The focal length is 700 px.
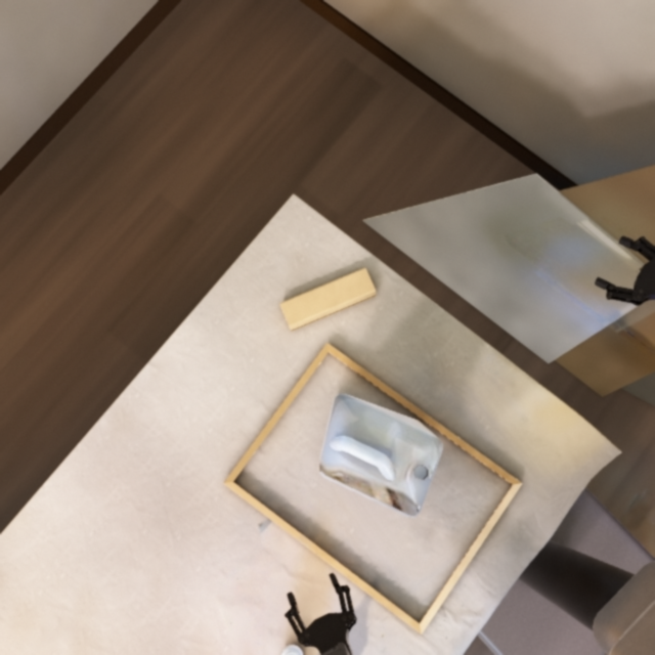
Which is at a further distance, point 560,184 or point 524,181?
point 560,184

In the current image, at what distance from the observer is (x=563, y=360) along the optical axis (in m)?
2.155

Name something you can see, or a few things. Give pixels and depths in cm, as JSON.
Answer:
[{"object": "pale yellow block", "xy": [314, 301], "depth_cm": 130.5}, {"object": "plastic jug", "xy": [396, 456], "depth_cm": 107.0}]

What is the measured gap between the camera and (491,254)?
196.5 cm

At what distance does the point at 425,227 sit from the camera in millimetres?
2077

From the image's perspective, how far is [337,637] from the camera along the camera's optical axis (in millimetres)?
1021

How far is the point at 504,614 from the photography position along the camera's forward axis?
181.7cm

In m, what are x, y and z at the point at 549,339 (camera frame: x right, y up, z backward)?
(0.659, -0.035, -2.087)

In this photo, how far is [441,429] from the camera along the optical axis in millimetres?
1265

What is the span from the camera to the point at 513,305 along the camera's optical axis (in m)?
2.079

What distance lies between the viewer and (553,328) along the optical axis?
80.05 inches

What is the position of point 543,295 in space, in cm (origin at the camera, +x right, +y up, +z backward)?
(60.1, 9.0, -194.9)

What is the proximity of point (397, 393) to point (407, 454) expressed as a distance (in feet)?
0.722

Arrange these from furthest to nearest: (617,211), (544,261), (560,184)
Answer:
(560,184)
(544,261)
(617,211)

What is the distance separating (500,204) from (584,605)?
965mm

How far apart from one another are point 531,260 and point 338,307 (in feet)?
2.575

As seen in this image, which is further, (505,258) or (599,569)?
(505,258)

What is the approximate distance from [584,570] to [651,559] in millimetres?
603
